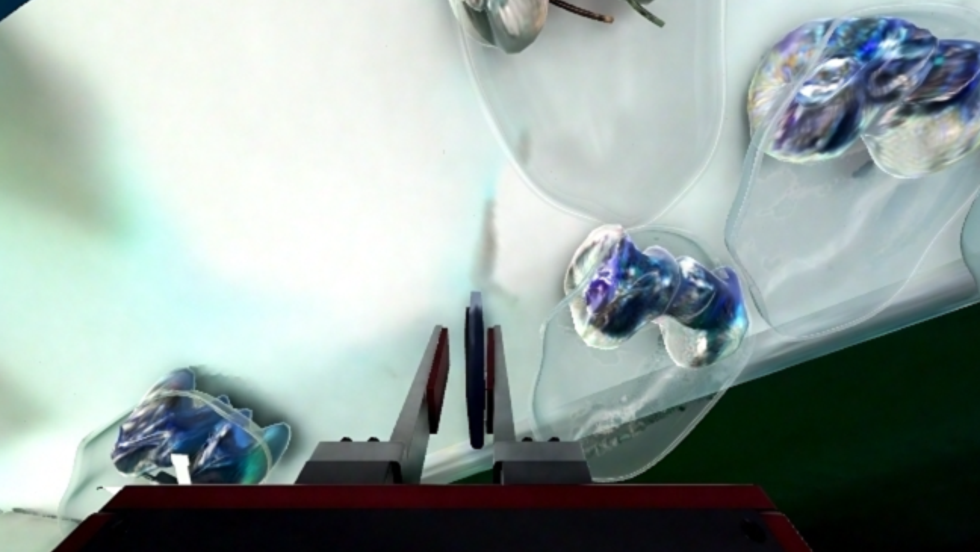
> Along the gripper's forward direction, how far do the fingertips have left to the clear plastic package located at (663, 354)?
36 millimetres
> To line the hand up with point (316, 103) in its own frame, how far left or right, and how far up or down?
79 millimetres to the left / 117 millimetres up
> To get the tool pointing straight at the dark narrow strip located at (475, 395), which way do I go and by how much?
0 millimetres to the right / 67 millimetres down
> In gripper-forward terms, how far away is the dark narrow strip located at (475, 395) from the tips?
38 millimetres
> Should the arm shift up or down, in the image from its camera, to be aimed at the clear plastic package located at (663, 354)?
down
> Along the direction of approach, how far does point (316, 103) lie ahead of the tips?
44 millimetres
